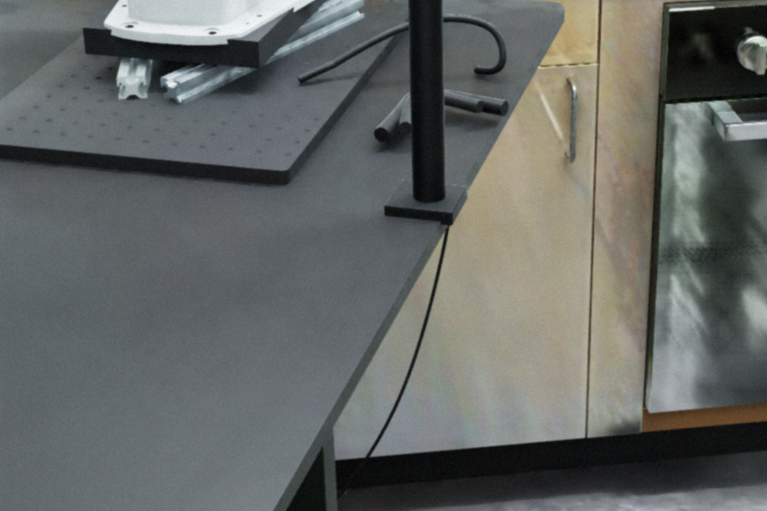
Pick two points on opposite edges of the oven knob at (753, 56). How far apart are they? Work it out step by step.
True size ~ 4.6 cm
Edge pixels: (746, 67), (766, 37)
Apparent size = sqrt((766 - 746)**2 + (67 - 37)**2) = 36 px
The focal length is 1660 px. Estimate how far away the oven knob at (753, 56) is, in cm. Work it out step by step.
Depth = focal length * true size / apparent size = 1660 * 4.6 / 36 = 212.1 cm
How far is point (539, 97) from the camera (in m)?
2.115
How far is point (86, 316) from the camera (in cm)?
116.2
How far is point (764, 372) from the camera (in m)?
2.318
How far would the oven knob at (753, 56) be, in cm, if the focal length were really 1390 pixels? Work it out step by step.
Depth = focal length * true size / apparent size = 1390 * 4.6 / 36 = 177.6 cm
